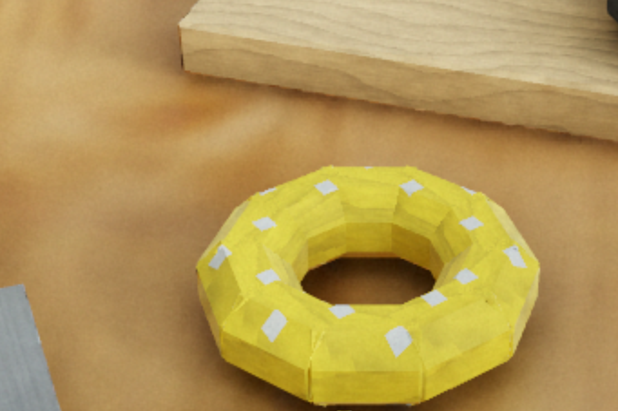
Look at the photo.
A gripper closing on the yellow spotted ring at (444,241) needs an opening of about 0.055 metres.
